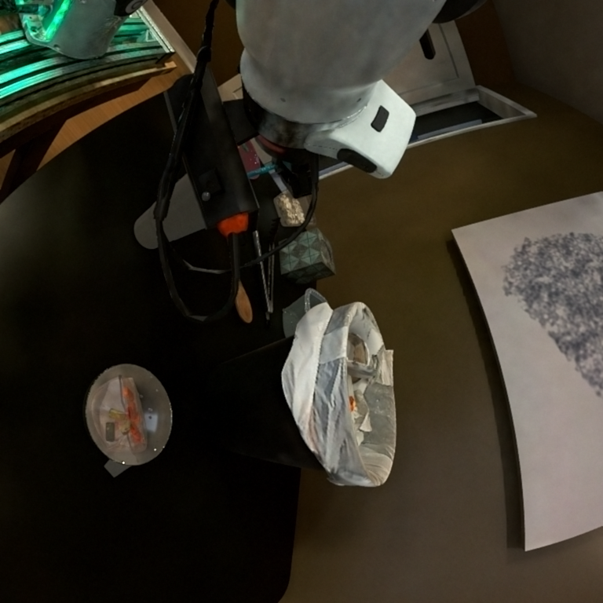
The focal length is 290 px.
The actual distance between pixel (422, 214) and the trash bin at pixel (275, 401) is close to 98.1 centimetres.
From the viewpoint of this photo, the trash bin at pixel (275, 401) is 36.5 centimetres away.
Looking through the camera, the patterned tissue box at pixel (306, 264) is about 80.8 centimetres away.
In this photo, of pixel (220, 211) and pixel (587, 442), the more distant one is pixel (587, 442).
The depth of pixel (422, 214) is 105.7 centimetres.
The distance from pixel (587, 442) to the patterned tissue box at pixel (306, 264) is 83.3 centimetres.
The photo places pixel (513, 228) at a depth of 75.2 centimetres.
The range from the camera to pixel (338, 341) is 33.7 centimetres.
